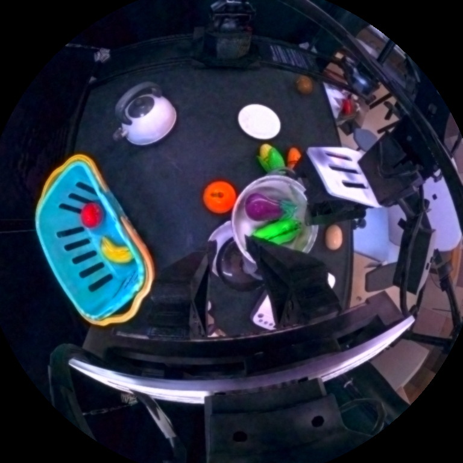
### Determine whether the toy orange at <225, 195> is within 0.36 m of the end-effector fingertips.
Yes

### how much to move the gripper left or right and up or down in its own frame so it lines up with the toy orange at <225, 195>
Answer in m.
The sideways and vertical offset from the gripper's axis to the toy orange at <225, 195> is 0.001 m right and 0.012 m down.

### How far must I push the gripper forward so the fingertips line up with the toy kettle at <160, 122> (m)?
Roughly 0.226 m ahead of the tips.

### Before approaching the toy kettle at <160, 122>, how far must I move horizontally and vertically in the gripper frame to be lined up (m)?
The gripper should go 0.123 m left and 0.129 m up.

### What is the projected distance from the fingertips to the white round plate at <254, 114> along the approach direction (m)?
Around 0.302 m to go.

